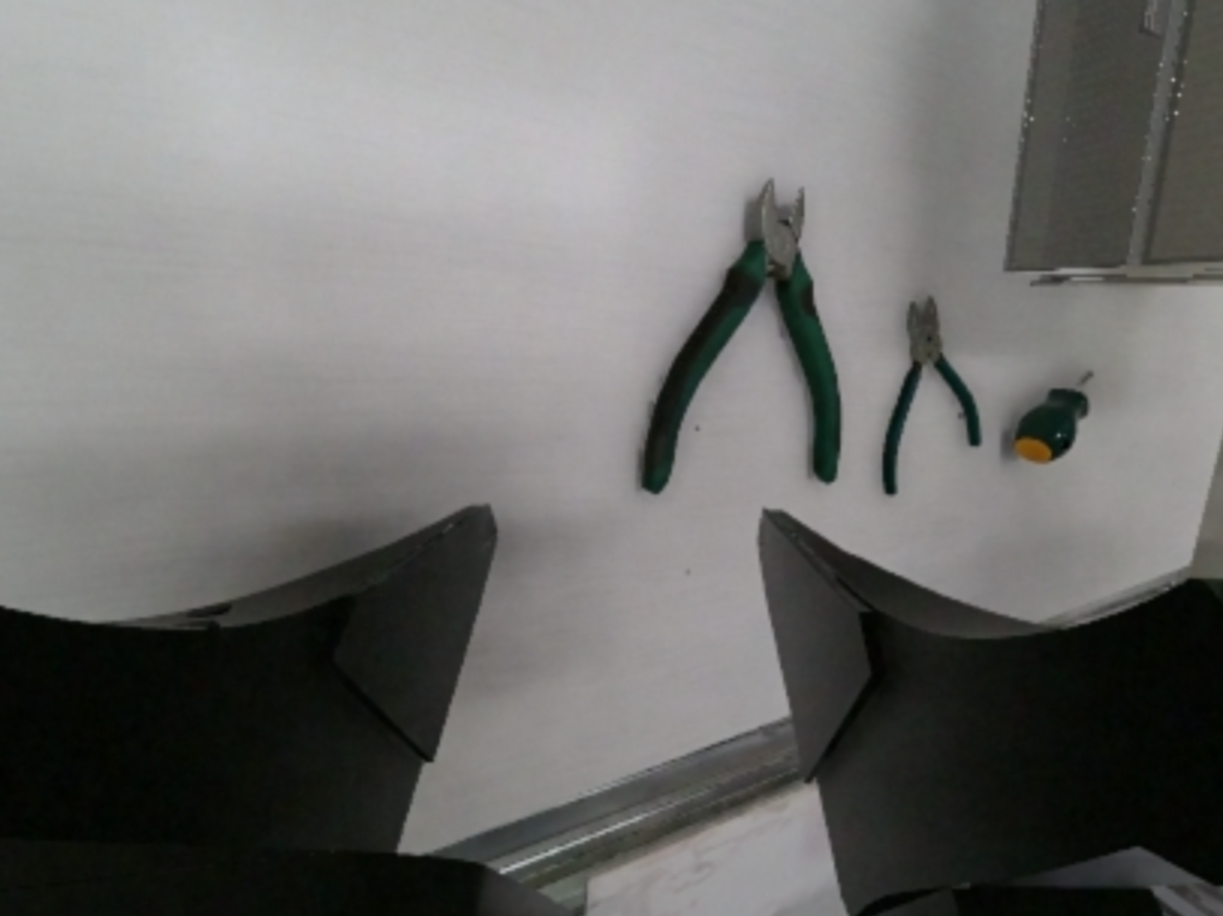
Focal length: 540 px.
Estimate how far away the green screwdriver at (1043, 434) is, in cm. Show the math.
Physical size ≈ 6.5 cm
Opposite edges: (1021, 457), (1083, 395)
Size in pixels = √((1083 - 1021)² + (457 - 395)²) = 88 px
Distance = focal length × physical size / size in pixels = 540 × 6.5 / 88 = 39.9 cm
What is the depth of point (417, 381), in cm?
21.3
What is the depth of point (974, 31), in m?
0.314
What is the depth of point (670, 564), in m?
0.285
